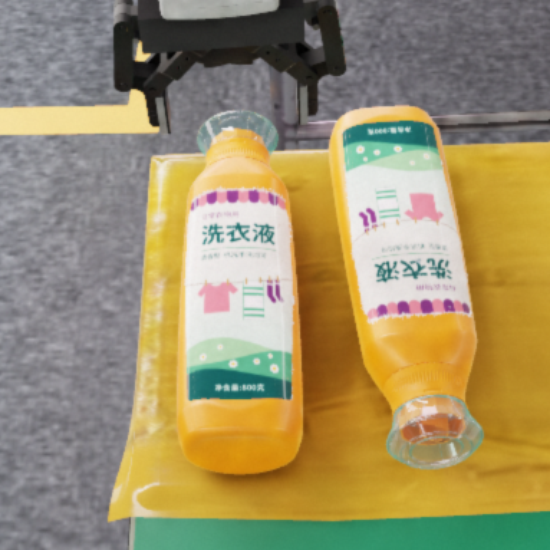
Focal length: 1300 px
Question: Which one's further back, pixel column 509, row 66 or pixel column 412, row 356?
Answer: Pixel column 509, row 66

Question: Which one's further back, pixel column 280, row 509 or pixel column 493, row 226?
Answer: Pixel column 493, row 226

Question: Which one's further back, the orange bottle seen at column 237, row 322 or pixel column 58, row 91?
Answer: Pixel column 58, row 91

